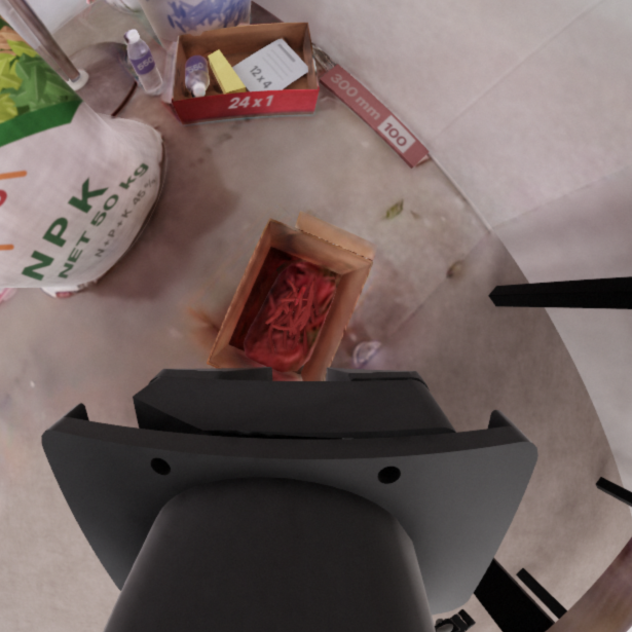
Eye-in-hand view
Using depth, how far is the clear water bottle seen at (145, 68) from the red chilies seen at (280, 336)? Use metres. 0.697 m
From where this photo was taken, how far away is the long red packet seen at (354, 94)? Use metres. 0.727 m
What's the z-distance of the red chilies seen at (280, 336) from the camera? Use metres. 0.658 m
